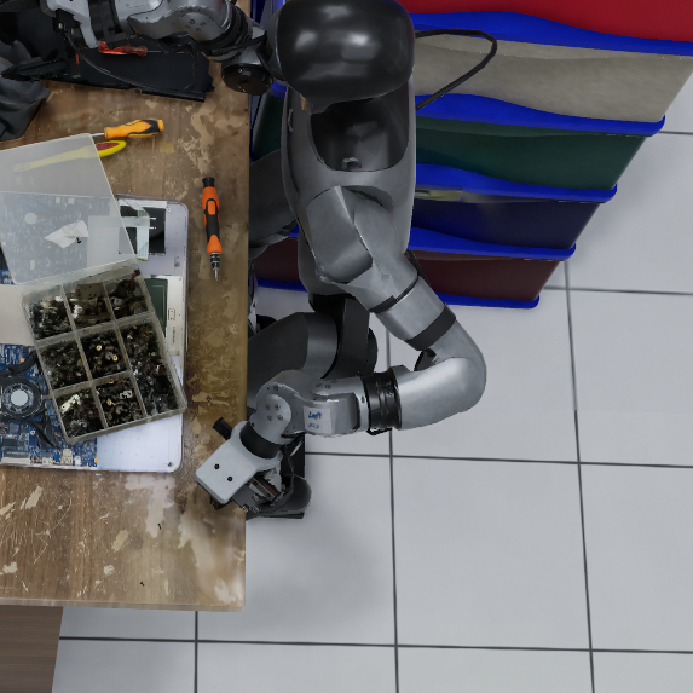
depth difference (the spot at <631, 140> farther than the clear organizer box located at <75, 215>)	38 cm
the spot at <596, 283> depth estimate	335 cm
Euclidean distance the spot at <631, 140> to the clear organizer box located at <75, 215>	82 cm
depth to the spot at <145, 235>	239 cm
the spot at <676, 269> vs the spot at <15, 359> farther	the spot at <676, 269>
estimated 3D distance, the spot at <596, 283> to the spot at <51, 53>	121 cm
camera range to the spot at <259, 198>	259 cm
distance the spot at <145, 235> to the spot at <259, 198>	24 cm
